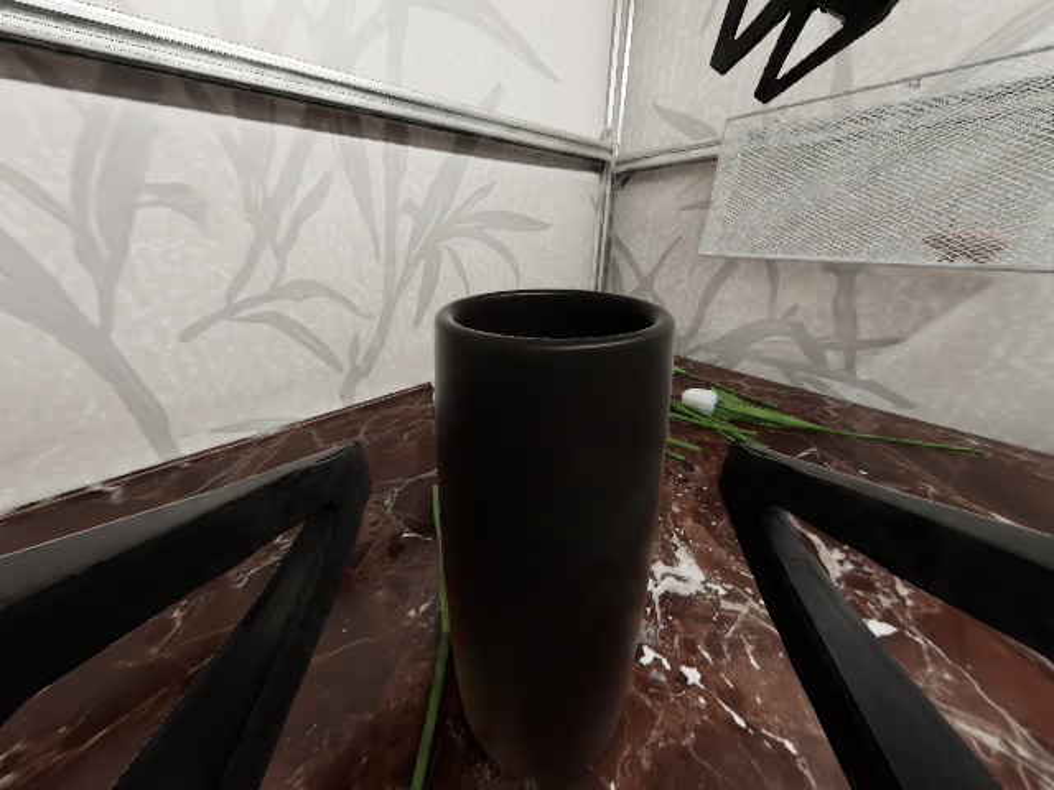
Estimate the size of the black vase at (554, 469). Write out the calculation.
Real size ≈ 21.1 cm
Edge pixels: (554, 288), (554, 779)
Apparent size = 779 - 288 = 491 px
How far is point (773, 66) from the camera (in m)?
0.28
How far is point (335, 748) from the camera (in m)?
0.16
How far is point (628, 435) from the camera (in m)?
0.08
